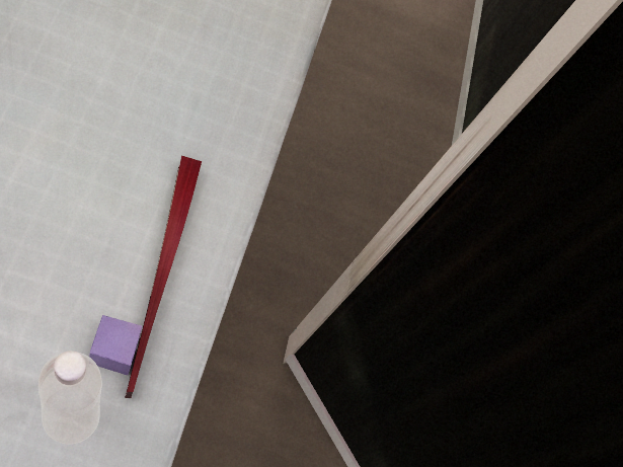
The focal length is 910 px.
Relative to the camera, the narrow dark red wedge at (172, 235) sits at a depth of 118.7 centimetres.
The z-distance from the camera to the spot at pixel (353, 461) is 185.8 centimetres.
Seen from the camera, the purple cube at (105, 354) lies at a depth of 109.4 centimetres.
Measured from the camera, the clear water bottle at (80, 414) is 96.4 centimetres away.
The spot at pixel (622, 358) is at a depth of 102.0 centimetres.
